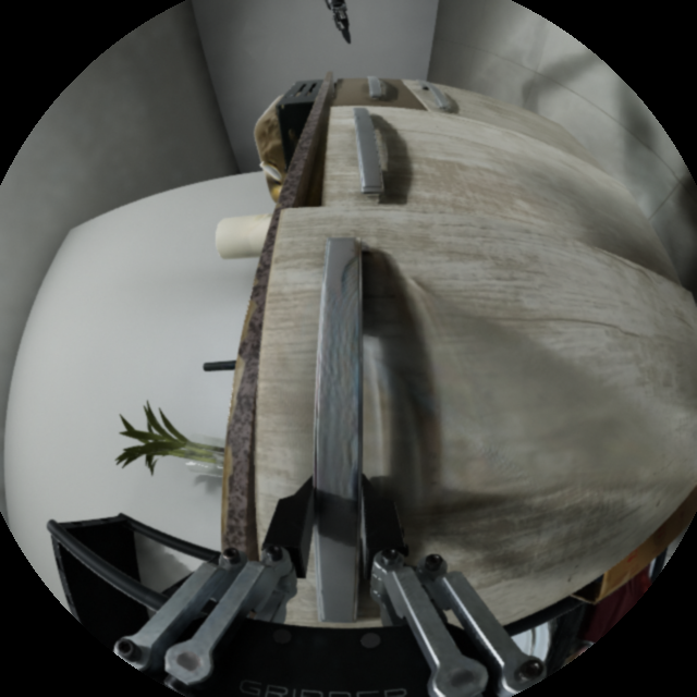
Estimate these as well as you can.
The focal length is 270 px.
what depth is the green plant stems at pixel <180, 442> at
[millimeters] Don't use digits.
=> Four hundred twelve millimetres
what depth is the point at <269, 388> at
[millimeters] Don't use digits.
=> One hundred forty-five millimetres
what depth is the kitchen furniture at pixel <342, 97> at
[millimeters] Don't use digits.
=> Three hundred forty-seven millimetres
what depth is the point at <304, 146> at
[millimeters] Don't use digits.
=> Two hundred forty-five millimetres
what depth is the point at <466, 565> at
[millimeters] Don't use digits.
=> One hundred twelve millimetres
